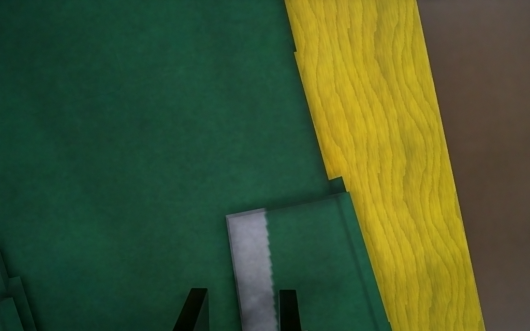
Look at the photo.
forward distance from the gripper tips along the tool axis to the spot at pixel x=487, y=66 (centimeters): 9
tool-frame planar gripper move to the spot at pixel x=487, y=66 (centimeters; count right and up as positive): +15, +11
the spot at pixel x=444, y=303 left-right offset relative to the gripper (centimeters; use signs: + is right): +9
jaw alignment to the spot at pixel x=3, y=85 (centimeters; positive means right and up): -10, +9
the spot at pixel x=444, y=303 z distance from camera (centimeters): 18
